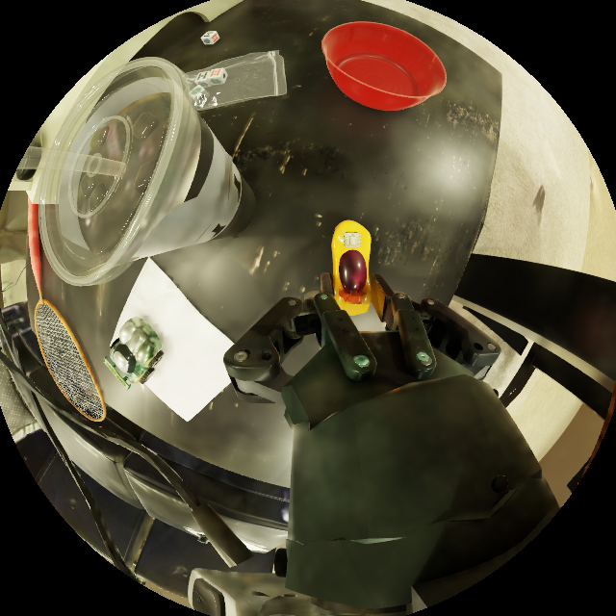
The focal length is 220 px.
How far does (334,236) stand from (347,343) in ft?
0.32

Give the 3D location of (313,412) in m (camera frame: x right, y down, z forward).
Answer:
(0.002, 0.033, 0.066)

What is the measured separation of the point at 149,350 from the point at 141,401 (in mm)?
151

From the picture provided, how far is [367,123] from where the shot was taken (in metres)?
0.16

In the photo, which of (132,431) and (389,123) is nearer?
(389,123)

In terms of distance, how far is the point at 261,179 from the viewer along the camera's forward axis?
0.18 metres

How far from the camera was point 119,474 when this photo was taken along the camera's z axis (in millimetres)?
396

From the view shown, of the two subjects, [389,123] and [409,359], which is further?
[389,123]

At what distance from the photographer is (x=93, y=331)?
23.1 cm

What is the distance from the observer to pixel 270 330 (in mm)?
101

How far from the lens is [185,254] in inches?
7.87

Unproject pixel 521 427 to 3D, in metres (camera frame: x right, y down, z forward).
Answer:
(1.428, 0.803, 0.836)

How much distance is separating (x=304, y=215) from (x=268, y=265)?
0.06 meters

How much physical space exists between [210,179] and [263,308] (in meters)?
0.15

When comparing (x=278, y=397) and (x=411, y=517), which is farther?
(x=278, y=397)

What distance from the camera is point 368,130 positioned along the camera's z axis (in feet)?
0.53

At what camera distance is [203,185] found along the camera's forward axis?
0.230ft
